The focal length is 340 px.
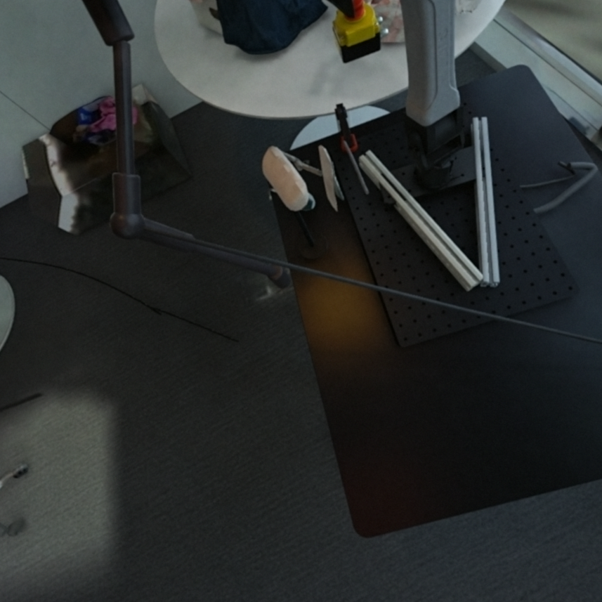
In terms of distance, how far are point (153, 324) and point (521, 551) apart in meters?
1.709

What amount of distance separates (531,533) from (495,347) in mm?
1026

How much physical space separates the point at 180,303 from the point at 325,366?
125.0 cm

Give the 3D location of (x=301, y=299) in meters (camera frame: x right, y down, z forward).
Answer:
(0.002, -0.006, 0.665)

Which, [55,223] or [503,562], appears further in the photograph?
[55,223]

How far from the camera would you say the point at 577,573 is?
3.647 feet

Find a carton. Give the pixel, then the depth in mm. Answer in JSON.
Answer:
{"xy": [48, 165], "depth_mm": 1763}

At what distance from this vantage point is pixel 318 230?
69.4 cm

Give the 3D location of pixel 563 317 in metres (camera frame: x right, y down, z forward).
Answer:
(0.434, 0.026, 0.551)

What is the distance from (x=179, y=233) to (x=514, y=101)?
0.716 metres

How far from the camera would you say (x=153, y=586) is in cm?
141.1

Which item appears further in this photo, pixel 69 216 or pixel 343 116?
pixel 69 216

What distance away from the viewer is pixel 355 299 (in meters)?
0.640

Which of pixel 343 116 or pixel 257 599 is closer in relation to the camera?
pixel 343 116

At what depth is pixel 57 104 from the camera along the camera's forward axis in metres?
1.743

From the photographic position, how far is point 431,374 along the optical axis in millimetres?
577

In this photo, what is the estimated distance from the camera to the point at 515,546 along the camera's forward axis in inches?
45.93

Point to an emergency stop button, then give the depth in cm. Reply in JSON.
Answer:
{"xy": [368, 34], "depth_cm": 61.7}

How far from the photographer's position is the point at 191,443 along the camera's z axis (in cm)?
151.3
